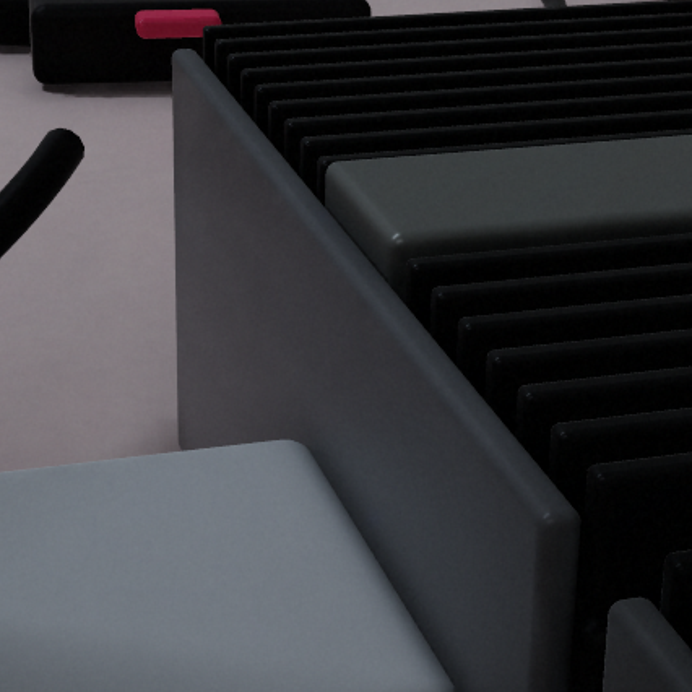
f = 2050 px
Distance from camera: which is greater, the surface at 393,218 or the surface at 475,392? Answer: the surface at 393,218
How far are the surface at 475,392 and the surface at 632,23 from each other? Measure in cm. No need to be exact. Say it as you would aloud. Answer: ten centimetres
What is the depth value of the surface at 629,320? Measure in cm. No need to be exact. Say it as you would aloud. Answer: sixteen centimetres
